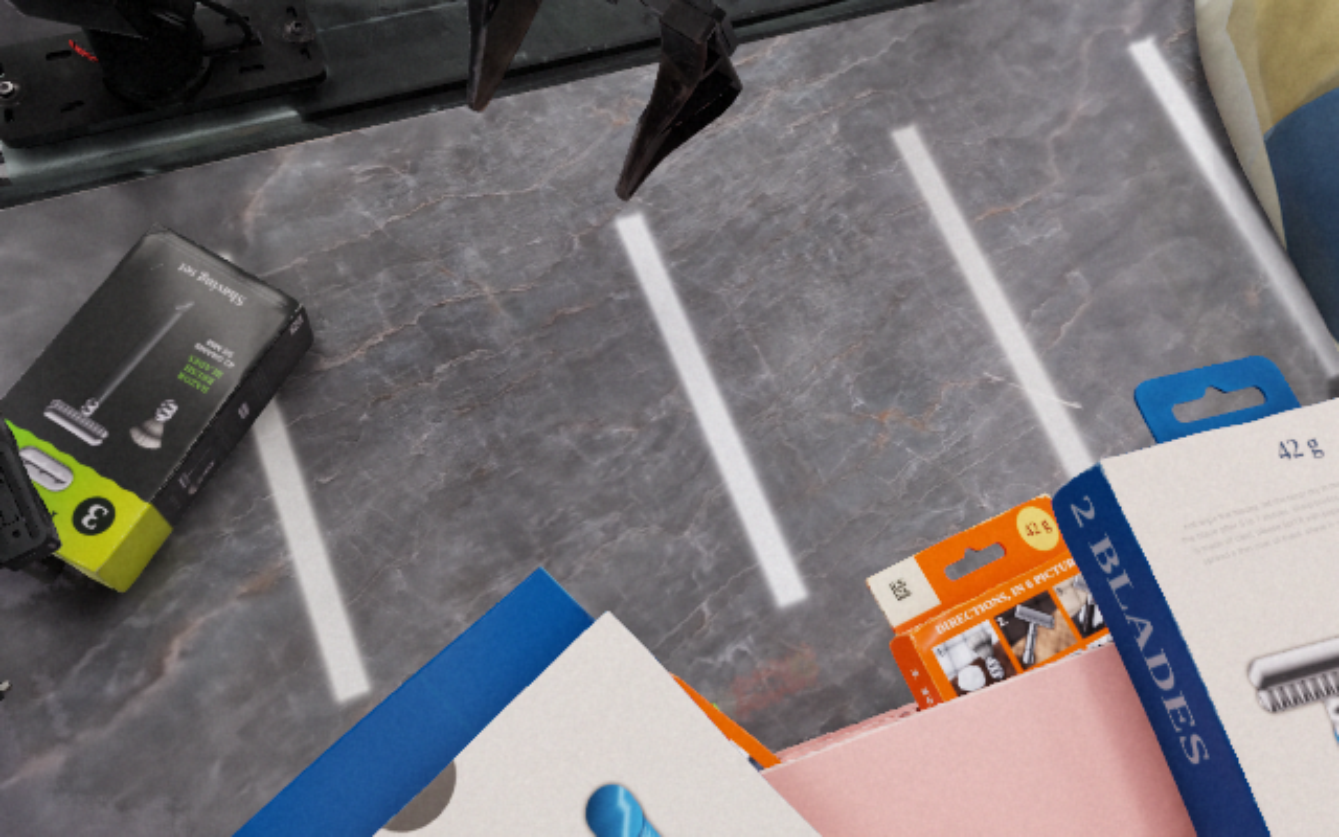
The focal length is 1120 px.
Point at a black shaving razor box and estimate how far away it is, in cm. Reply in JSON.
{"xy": [210, 331], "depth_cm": 62.1}
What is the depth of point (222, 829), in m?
0.581
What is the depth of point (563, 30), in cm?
79.3
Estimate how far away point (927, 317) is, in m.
0.753
